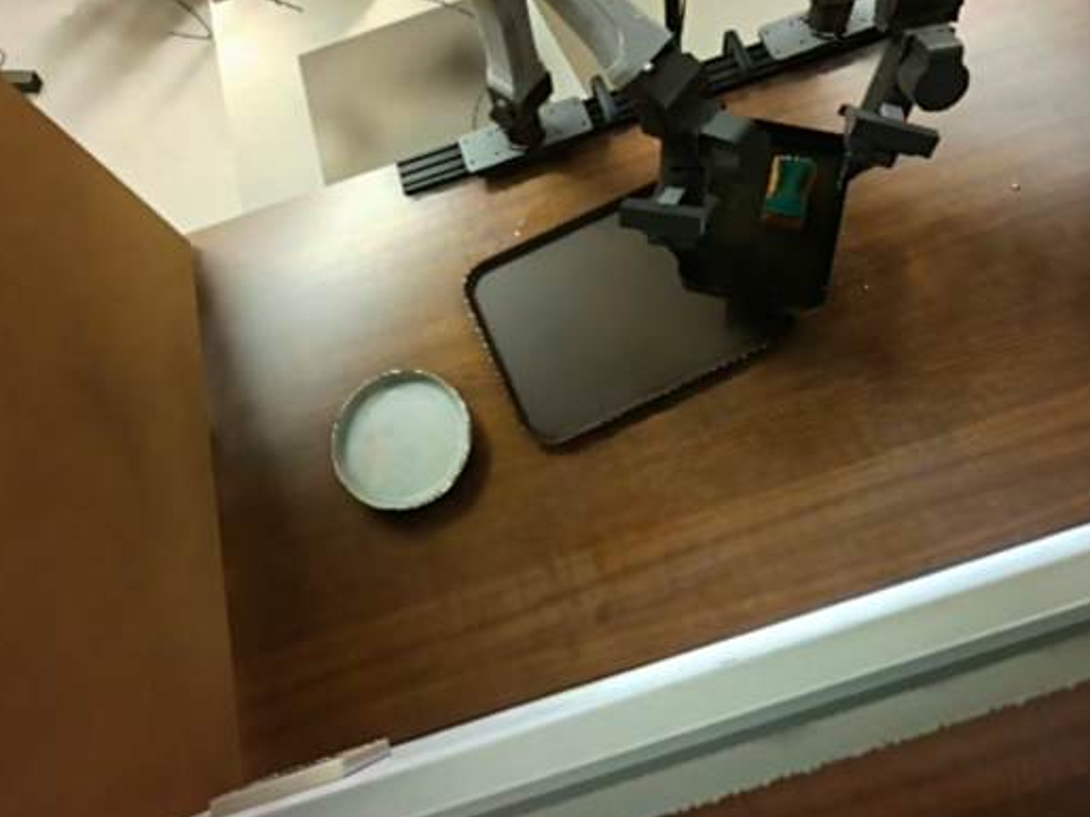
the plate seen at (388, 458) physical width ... 0.183 m
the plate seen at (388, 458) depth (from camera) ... 0.990 m
